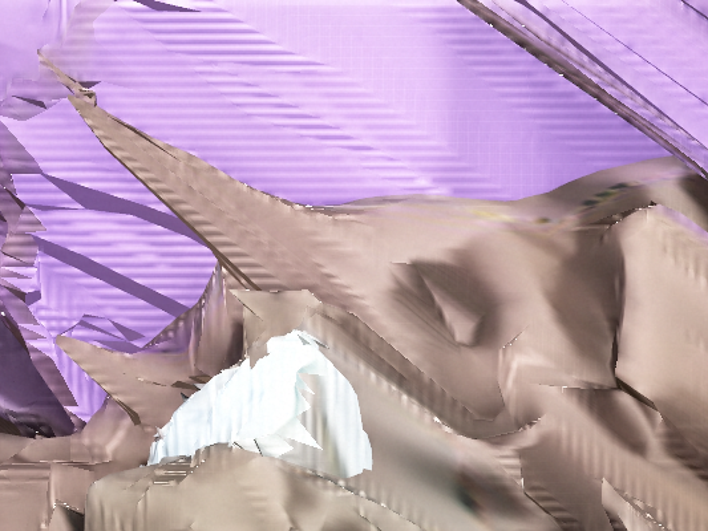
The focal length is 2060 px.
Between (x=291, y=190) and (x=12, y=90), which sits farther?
(x=291, y=190)

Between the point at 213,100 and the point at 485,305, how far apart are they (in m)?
0.067

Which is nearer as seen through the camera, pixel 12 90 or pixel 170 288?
pixel 12 90

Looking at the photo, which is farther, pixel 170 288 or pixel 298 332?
pixel 170 288

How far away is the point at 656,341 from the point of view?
39.8 cm

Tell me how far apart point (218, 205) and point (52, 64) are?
0.041m

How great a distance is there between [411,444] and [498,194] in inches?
2.77

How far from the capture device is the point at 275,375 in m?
0.365

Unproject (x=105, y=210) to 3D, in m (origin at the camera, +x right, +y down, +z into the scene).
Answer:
(-0.048, -0.011, 0.396)

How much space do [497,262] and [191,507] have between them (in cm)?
9.1

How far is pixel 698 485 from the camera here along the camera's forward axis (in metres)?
0.394

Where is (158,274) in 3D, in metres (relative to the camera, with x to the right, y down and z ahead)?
(-0.039, 0.002, 0.410)

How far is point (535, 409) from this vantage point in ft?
1.271

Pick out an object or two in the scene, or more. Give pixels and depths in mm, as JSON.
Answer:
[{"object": "small white scrap", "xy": [314, 394], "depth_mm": 361}]

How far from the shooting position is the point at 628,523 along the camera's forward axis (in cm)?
36.2

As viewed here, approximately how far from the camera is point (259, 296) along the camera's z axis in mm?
381

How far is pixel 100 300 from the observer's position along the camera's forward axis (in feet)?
1.354

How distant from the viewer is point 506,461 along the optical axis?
0.377 m
